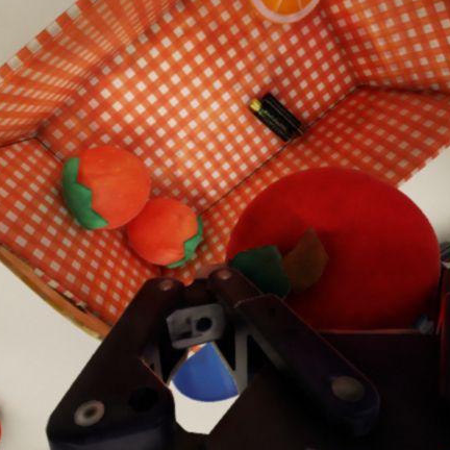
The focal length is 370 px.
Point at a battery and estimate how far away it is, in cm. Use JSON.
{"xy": [290, 122], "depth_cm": 28.6}
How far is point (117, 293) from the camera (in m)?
0.228
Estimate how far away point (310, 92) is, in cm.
29.3
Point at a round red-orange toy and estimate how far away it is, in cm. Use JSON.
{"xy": [113, 176], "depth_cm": 21.9}
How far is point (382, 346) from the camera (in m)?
0.093
